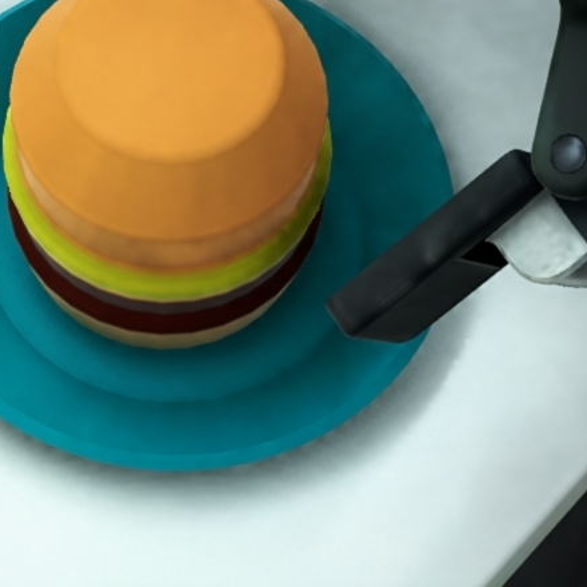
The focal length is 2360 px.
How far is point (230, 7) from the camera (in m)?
0.36
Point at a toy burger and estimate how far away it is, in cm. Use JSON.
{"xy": [151, 151], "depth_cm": 35.1}
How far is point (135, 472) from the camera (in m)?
0.40
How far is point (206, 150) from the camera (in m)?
0.35
